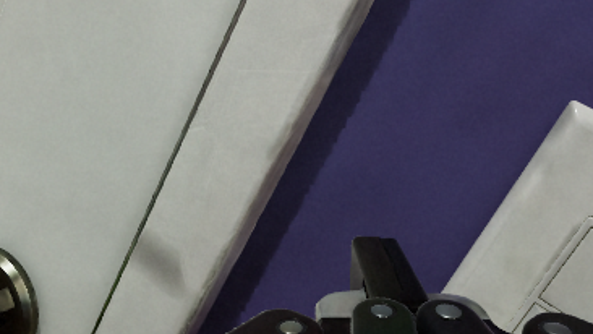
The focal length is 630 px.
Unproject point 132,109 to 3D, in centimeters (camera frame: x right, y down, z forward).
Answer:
(-7.6, -2.7, 28.4)

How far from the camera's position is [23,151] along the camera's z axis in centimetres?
31.6

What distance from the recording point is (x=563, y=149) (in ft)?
0.688

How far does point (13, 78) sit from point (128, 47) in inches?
2.98

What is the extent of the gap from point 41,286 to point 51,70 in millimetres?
115

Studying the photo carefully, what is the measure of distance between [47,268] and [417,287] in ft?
0.794

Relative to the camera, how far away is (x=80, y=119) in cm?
29.7

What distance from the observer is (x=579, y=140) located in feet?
0.681

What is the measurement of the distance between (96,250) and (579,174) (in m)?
0.217

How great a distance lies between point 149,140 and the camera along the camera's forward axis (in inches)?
11.16

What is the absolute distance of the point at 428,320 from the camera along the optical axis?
0.122 meters

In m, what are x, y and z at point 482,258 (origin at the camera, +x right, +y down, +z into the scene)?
(0.064, 0.032, 0.226)

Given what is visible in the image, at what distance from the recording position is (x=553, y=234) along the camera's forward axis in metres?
0.215

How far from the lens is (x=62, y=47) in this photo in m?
0.295

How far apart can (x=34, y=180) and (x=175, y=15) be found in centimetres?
12.1

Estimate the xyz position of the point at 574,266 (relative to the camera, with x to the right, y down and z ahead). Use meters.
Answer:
(0.090, 0.032, 0.213)

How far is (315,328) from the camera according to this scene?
11.7cm
